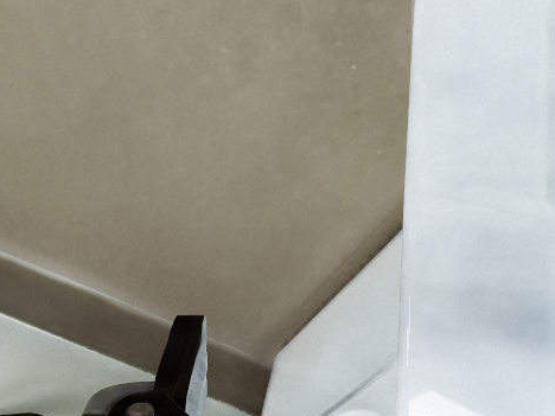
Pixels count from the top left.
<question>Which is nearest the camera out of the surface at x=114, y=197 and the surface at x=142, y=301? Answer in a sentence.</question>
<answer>Between the surface at x=114, y=197 and the surface at x=142, y=301, the lens is nearest to the surface at x=114, y=197.</answer>
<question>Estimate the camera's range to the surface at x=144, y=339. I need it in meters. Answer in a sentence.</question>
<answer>The surface at x=144, y=339 has a depth from the camera of 1.52 metres.</answer>
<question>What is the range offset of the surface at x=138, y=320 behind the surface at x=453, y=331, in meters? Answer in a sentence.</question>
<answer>Compared with the surface at x=453, y=331, the surface at x=138, y=320 is farther from the lens by 1.40 metres.</answer>
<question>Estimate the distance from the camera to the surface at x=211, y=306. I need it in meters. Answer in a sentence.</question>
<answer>As far as I can tell, the surface at x=211, y=306 is 1.47 metres from the camera.</answer>
